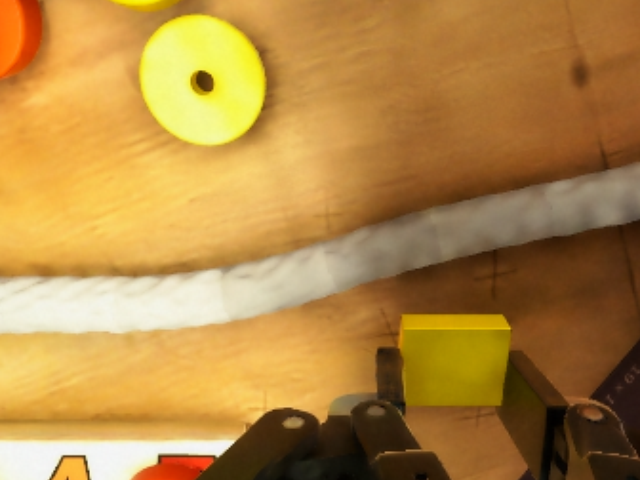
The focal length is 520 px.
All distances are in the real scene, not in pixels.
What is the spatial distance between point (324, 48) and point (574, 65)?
0.254 ft

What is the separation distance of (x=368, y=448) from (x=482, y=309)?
9.7 cm

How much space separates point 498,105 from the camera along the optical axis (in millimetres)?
164

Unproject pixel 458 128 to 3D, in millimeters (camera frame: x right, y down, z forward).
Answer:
(45, -36, 167)

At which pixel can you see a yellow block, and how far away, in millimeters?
(427, 347), 151 millimeters

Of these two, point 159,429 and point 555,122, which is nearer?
point 555,122

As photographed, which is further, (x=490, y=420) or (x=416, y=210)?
(x=490, y=420)

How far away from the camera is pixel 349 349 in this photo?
0.193 meters

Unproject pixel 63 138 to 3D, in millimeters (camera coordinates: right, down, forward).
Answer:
(-80, -32, 175)

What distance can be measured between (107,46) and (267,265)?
0.267 feet

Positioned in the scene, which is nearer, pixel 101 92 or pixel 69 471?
pixel 101 92

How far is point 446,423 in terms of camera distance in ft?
0.657

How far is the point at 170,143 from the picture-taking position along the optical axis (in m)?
0.174

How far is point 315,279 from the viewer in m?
0.168

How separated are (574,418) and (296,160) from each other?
0.110 metres

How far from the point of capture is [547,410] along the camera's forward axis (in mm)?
122

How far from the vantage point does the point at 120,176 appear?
0.583ft

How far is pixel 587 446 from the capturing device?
102mm
